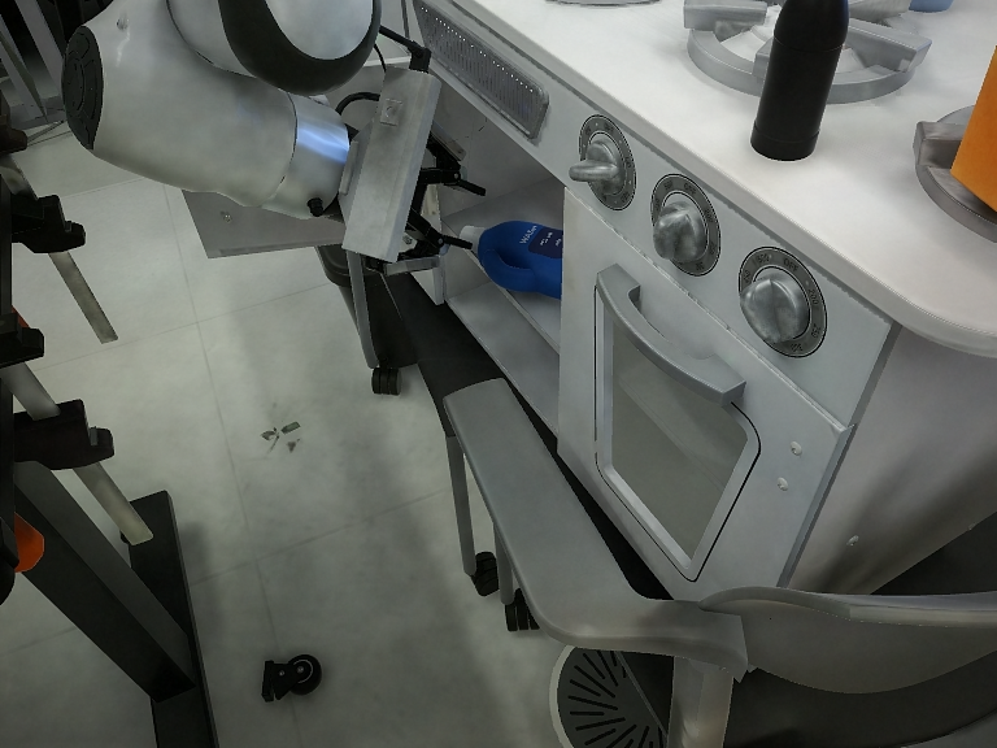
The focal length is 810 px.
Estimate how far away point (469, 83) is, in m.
0.616
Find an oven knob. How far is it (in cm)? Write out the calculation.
Pixel: (674, 229)
Opposite edges: (679, 201), (679, 261)
Span in the image = 261 − 201 = 60 px
Physical span ≈ 3.3 cm
Distance from the camera = focal length × physical span / span in the image = 810 × 3.3 / 60 = 44.5 cm
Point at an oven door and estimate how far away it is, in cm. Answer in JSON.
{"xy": [718, 426], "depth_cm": 51.6}
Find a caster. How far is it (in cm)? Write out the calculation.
Pixel: (307, 678)
Opposite edges: (262, 682), (321, 670)
Span in the image = √((321 − 262)² + (682 − 670)²) = 60 px
Physical span ≈ 8.1 cm
Distance from the camera = focal length × physical span / span in the image = 810 × 8.1 / 60 = 109.3 cm
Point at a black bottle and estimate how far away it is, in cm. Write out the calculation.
Pixel: (806, 73)
Opposite edges: (766, 70), (831, 84)
Span in the image = √((831 − 766)² + (84 − 70)²) = 66 px
Physical span ≈ 3.1 cm
Distance from the camera = focal length × physical span / span in the image = 810 × 3.1 / 66 = 38.0 cm
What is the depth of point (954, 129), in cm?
37.6
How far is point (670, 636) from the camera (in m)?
0.482
